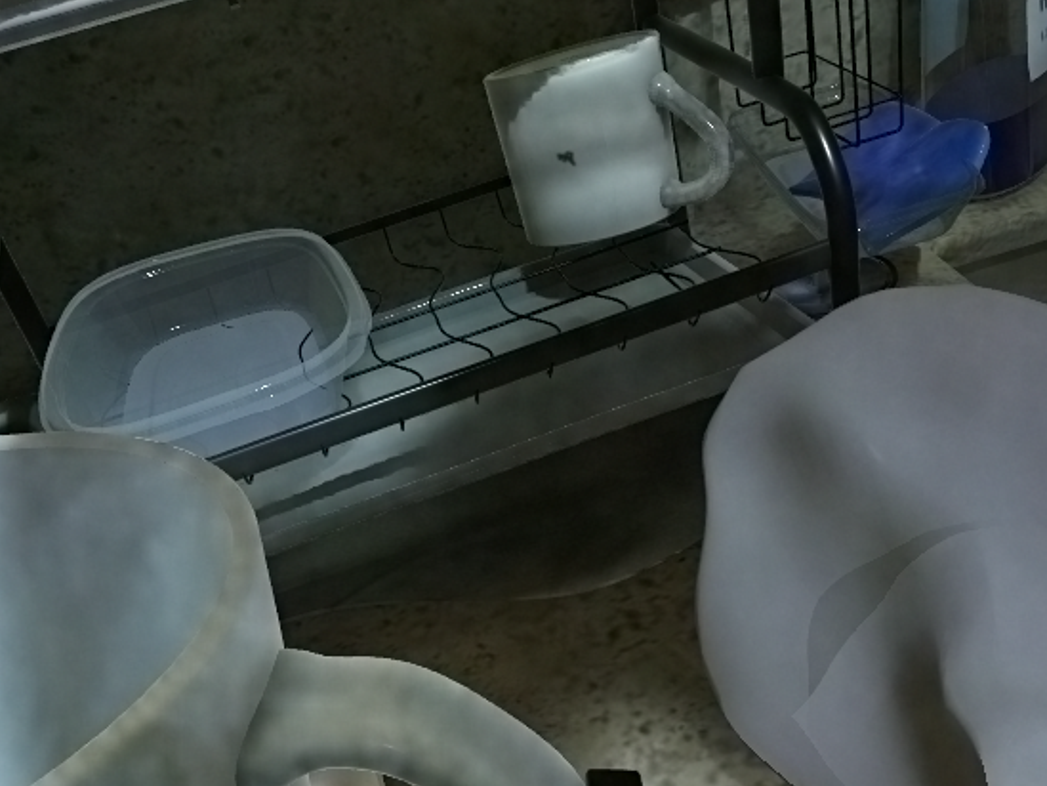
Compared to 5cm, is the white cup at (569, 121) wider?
Yes

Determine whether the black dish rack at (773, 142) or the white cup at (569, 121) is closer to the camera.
white cup

